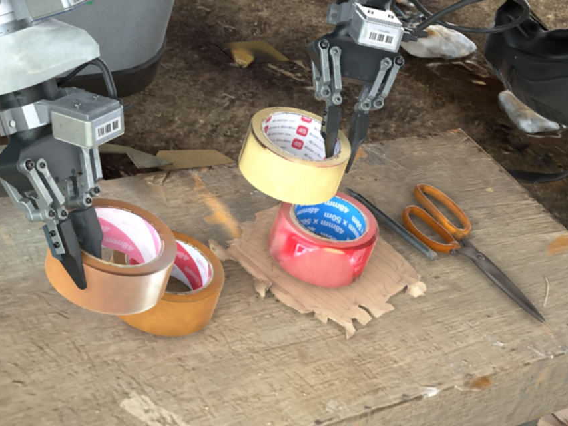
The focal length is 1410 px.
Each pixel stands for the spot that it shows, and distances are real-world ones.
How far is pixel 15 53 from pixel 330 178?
14.52 inches

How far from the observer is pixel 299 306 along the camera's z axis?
1.352m

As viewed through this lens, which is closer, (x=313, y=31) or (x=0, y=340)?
(x=0, y=340)

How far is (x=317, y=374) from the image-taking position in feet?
4.227

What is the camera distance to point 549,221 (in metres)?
1.619

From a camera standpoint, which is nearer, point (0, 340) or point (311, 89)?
point (0, 340)

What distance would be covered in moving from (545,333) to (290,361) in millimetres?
302

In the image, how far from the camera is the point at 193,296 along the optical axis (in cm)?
125.8

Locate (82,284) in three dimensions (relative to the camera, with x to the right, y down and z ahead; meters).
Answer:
(-0.163, 0.058, 1.146)

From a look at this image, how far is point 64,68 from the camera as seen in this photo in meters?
1.097

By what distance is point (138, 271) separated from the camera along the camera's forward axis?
3.782 ft

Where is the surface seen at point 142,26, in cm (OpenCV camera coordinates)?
(-18.8, -24.8, 188.9)

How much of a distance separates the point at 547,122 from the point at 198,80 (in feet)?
1.921

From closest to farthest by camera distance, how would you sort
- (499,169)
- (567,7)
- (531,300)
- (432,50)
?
(531,300) < (499,169) < (432,50) < (567,7)

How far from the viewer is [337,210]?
1435 mm

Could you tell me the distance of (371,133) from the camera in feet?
7.226

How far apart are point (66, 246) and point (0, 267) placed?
174mm
